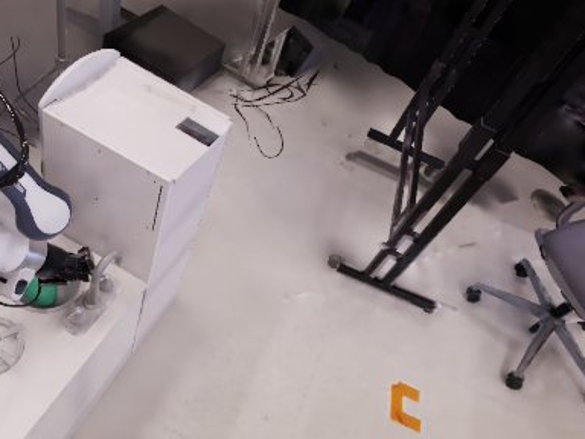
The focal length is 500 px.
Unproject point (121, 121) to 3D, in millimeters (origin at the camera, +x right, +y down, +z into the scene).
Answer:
(-351, -201, 1026)

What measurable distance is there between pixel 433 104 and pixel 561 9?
1286mm

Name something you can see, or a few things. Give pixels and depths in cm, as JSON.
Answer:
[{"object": "toy tap spout", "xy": [93, 284], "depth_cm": 107.5}]

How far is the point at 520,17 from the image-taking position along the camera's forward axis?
4.127 ft

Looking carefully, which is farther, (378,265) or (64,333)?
(378,265)

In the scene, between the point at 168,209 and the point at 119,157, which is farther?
the point at 168,209

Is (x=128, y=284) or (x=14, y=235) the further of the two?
(x=128, y=284)

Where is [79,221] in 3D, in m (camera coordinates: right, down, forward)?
(-0.501, 0.005, 1.182)

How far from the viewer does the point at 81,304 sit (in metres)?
1.139

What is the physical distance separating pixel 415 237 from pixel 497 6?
1.006 meters

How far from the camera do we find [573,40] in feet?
3.349

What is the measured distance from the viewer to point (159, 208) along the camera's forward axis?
1031 millimetres

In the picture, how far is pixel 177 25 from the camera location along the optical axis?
2412mm

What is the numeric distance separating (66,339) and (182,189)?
417 millimetres

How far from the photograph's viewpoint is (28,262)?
37.12 inches

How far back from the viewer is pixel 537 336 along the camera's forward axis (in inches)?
78.27

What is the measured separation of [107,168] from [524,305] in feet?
5.755

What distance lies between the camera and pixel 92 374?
4.018ft
